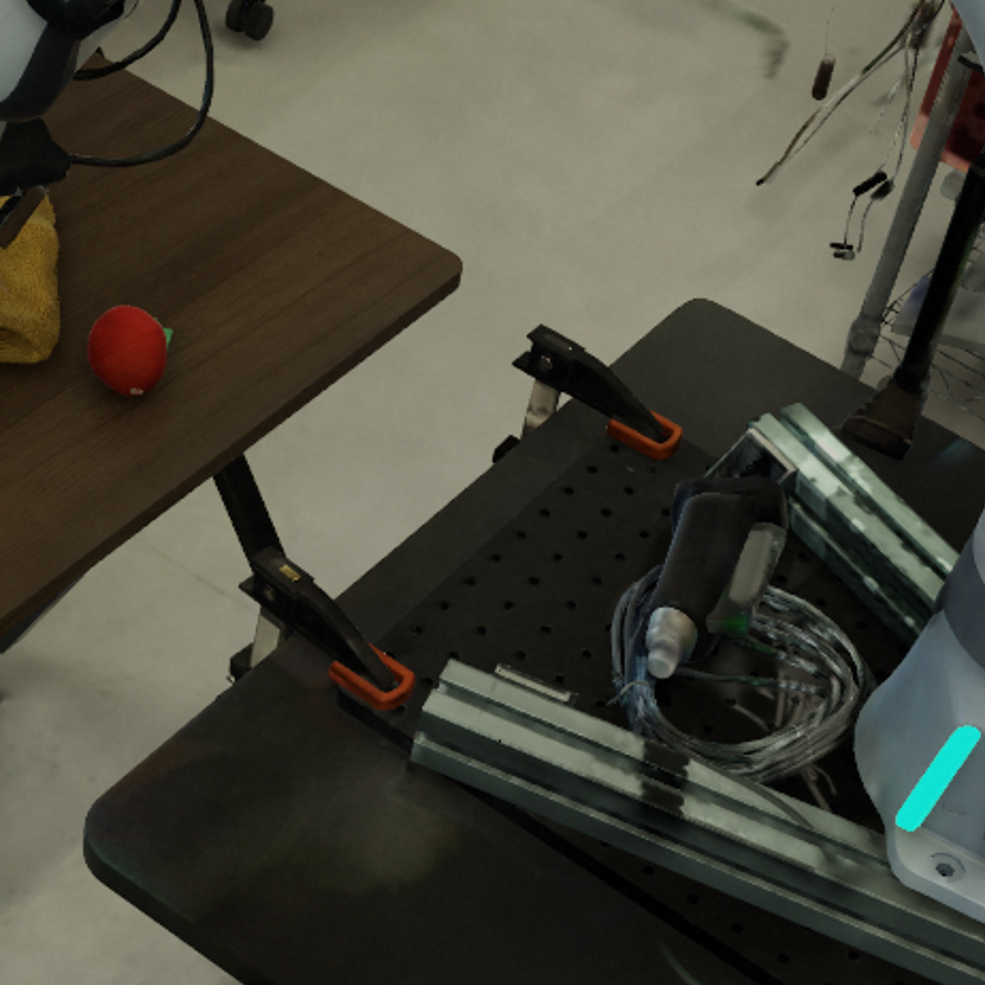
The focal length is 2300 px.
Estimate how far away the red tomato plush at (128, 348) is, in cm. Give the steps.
True size: about 5.2 cm
Edge pixels: (109, 387), (147, 312)
Size in pixels = sqrt((147 - 109)^2 + (387 - 312)^2) = 84 px
Depth = focal length * true size / size in pixels = 2300 * 5.2 / 84 = 142.4 cm
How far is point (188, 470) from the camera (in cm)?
140.1
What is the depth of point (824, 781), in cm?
116.8
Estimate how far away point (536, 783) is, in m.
1.13
